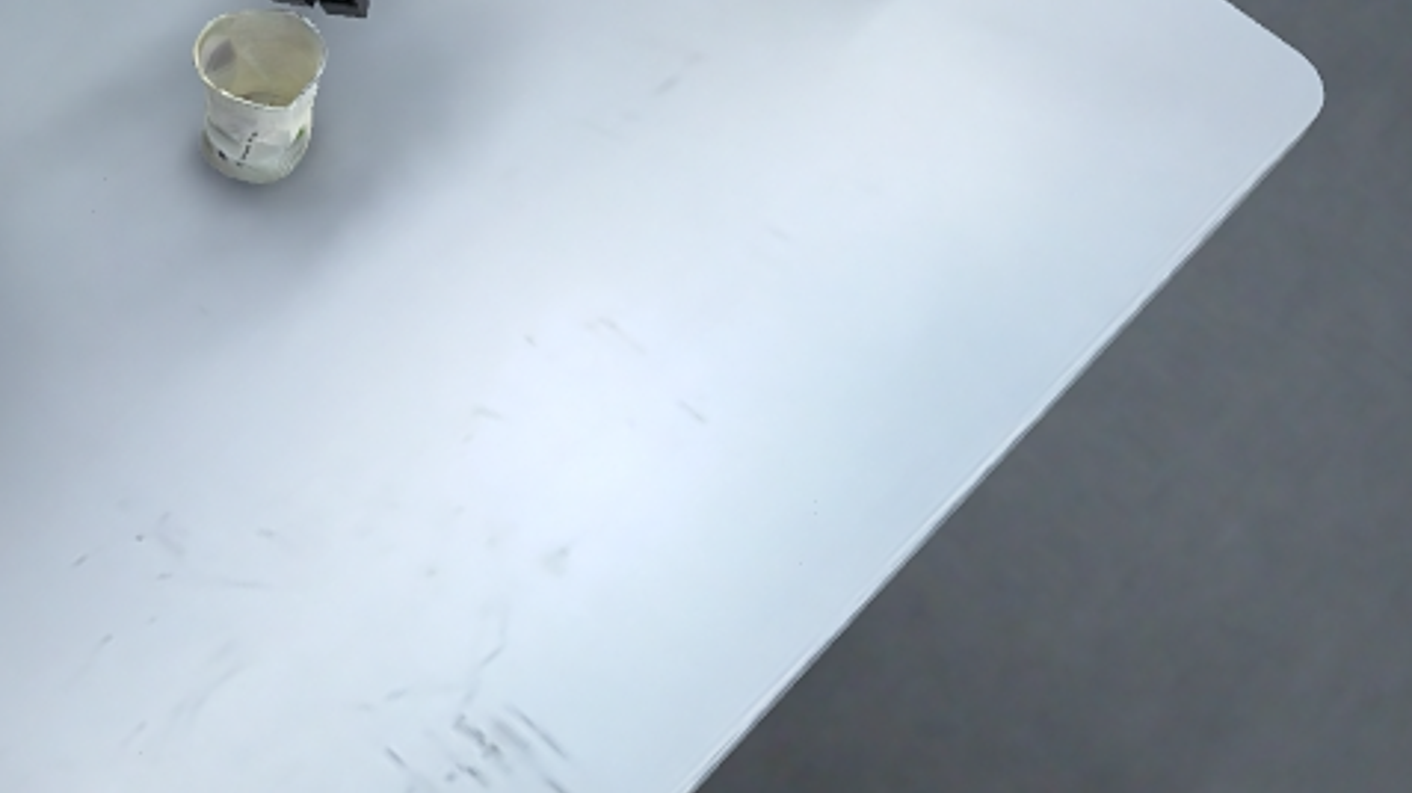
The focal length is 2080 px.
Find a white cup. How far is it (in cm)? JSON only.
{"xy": [270, 96], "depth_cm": 114.2}
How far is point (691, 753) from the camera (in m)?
0.99
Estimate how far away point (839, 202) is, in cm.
114.7
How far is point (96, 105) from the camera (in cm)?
113.6
